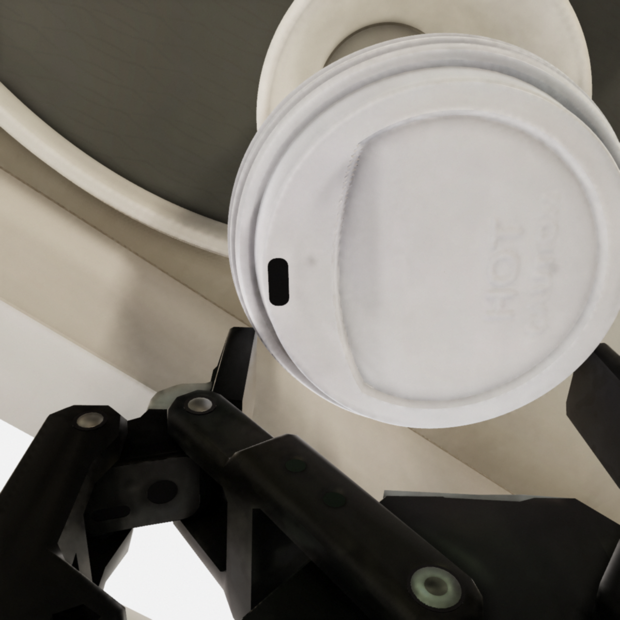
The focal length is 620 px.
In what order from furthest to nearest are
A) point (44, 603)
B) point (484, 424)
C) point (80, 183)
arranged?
1. point (484, 424)
2. point (80, 183)
3. point (44, 603)

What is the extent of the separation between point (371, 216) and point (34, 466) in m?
0.08

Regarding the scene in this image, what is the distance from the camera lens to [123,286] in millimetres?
283

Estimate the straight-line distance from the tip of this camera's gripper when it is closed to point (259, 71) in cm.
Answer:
15.3

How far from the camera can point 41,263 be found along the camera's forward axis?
0.26 m

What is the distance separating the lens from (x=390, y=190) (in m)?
0.12

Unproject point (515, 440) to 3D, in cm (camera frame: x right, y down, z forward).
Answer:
(11.8, 7.5, 35.8)

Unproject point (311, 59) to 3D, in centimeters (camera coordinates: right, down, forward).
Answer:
(0.0, -8.6, 21.4)

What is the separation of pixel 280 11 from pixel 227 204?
0.08 metres

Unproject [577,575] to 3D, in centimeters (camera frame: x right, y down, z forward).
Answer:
(3.5, 3.5, 8.3)

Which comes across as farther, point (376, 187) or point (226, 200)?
point (226, 200)

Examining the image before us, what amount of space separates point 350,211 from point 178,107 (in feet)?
0.56

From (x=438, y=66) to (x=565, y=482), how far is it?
1.028 ft

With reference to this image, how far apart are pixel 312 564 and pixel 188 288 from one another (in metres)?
0.25

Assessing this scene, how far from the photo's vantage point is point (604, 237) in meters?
0.13

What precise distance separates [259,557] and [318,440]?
185 mm

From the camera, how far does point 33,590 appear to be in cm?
7.3

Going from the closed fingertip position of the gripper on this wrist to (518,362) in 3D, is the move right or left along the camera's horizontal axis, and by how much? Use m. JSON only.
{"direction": "right", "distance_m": 0.020}

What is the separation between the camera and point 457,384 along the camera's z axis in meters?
0.14

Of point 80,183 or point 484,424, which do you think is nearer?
point 80,183

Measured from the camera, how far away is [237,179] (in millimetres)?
143

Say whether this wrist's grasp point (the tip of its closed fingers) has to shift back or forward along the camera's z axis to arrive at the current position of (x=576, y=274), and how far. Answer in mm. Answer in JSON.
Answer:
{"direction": "back", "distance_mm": 41}

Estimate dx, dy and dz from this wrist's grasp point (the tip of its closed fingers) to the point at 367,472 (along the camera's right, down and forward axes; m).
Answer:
(-0.001, 0.063, 0.112)

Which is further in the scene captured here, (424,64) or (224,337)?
(224,337)

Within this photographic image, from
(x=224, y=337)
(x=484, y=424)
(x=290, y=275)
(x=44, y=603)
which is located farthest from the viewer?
(x=484, y=424)

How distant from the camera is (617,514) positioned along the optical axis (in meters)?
0.38

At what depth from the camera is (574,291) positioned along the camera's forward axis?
132mm
